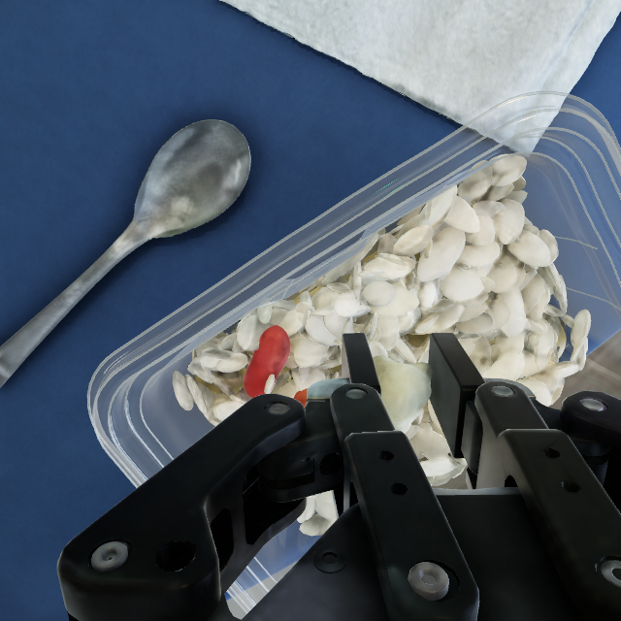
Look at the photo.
Which would the camera see as farther away: the surface at (309, 602) or the silver spoon seen at (163, 200)? Answer: silver spoon seen at (163, 200)
How far does the surface at (24, 245) lie from the point of view of this shot, in centimeters? Answer: 22.8
Work out how far the surface at (1, 464) is from the camera's viewpoint. Use centimeters. Answer: 26.0
